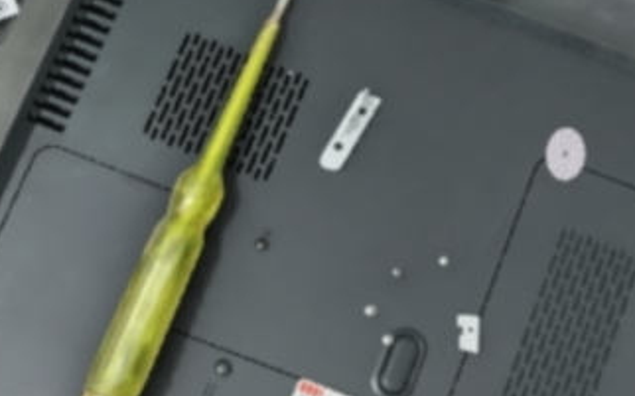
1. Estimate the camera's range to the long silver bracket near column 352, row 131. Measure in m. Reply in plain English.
Judging by eye, the long silver bracket near column 352, row 131 is 0.484 m from the camera.
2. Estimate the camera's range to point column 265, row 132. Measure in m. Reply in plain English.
Judging by eye, point column 265, row 132 is 0.489 m from the camera.
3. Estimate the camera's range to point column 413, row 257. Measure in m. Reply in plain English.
Judging by eye, point column 413, row 257 is 0.476 m from the camera.
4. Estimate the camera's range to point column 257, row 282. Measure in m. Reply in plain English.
Judging by eye, point column 257, row 282 is 0.471 m from the camera.
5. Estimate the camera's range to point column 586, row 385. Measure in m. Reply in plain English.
Judging by eye, point column 586, row 385 is 0.469 m from the camera.
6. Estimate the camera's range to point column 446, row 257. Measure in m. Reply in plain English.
Judging by eye, point column 446, row 257 is 0.477 m from the camera.
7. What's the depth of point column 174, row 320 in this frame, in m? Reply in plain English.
Point column 174, row 320 appears at a camera distance of 0.466 m.
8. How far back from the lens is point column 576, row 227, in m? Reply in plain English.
In this image, the depth of point column 576, row 227 is roughly 0.482 m.
